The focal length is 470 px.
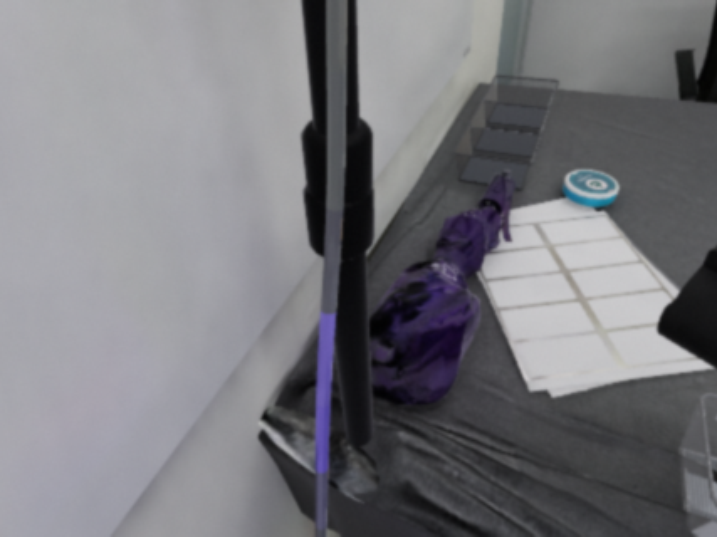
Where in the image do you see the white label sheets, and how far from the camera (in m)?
(603, 318), 0.545 m

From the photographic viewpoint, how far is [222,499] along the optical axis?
449 millimetres

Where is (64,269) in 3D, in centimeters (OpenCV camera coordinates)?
(-13.8, 0.0, 22.2)

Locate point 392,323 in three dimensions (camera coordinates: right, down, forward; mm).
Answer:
(33, 54, 466)

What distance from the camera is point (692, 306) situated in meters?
0.240

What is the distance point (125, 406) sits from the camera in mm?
277

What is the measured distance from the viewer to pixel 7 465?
219mm

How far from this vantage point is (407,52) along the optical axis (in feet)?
1.826

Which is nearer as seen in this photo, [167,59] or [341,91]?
[341,91]

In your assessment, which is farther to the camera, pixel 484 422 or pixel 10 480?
pixel 484 422

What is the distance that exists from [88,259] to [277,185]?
16.5 cm

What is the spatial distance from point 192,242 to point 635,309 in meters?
0.504

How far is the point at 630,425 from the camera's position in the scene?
0.452m

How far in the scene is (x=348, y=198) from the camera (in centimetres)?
25.2

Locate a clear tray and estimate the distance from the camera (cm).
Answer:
[507, 146], 80.5 cm

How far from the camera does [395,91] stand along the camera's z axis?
0.551 meters

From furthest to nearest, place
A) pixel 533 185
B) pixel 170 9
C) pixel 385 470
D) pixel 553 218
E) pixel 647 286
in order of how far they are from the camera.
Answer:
1. pixel 533 185
2. pixel 553 218
3. pixel 647 286
4. pixel 385 470
5. pixel 170 9

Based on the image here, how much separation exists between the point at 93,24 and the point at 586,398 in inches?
19.75

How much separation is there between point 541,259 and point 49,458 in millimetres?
567

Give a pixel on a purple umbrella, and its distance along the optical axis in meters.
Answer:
(417, 368), 0.458 meters
